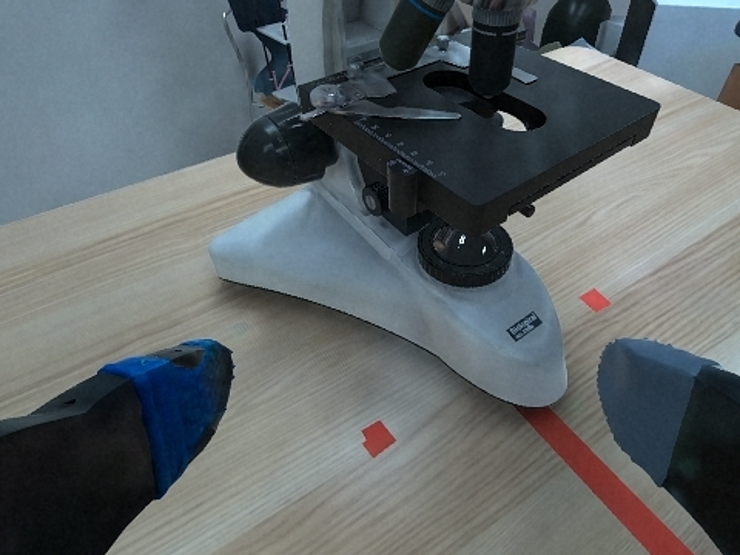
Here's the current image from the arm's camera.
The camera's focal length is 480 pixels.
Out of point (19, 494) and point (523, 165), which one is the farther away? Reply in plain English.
Between point (19, 494) and point (523, 165), the more distant from the lens is point (523, 165).

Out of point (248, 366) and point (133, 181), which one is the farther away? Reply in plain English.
Between point (248, 366) and point (133, 181), the more distant from the lens is point (133, 181).

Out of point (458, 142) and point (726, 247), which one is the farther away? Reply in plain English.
Between point (458, 142) and point (726, 247), the more distant from the lens is point (726, 247).

